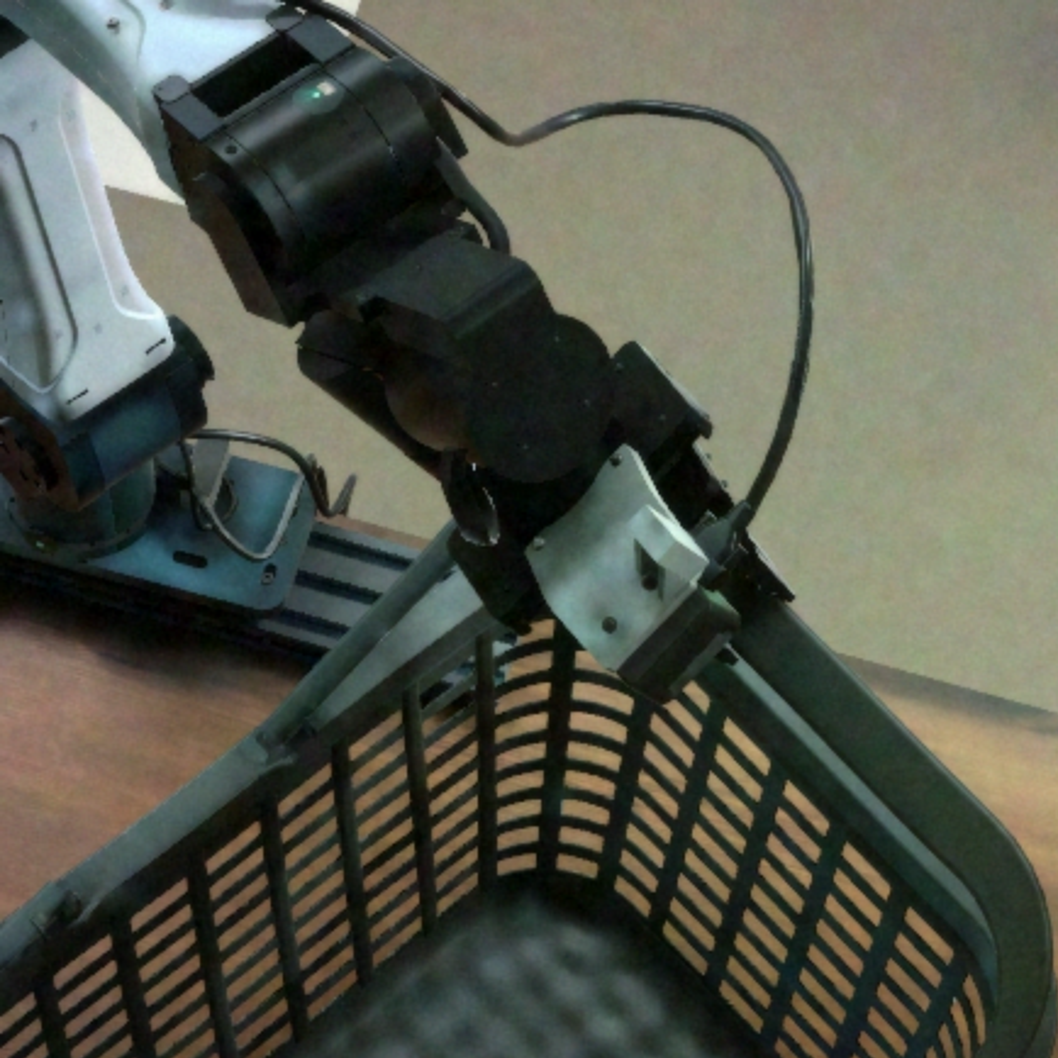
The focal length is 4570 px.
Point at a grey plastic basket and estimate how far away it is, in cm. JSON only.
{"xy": [635, 1049], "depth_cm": 193.6}
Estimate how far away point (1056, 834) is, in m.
2.028
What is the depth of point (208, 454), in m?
2.012
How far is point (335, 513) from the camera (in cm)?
203.9
